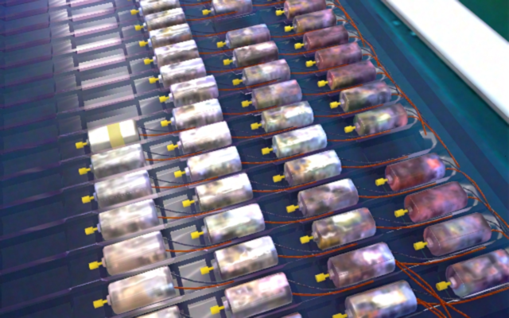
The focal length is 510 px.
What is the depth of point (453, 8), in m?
0.340
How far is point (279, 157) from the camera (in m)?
0.228
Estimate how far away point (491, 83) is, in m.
0.292
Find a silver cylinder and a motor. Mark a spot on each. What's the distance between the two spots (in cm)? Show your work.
Silver cylinder: at (99, 140), depth ≈ 23.8 cm
Motor: at (316, 164), depth ≈ 22.1 cm
Offset in the image plane ≈ 9.9 cm
Depth offset = 23.8 − 22.1 = 1.7 cm
Straight-line distance = √(offset in the image plane² + depth offset²) = √(9.9² + 1.7²) = 10.0 cm
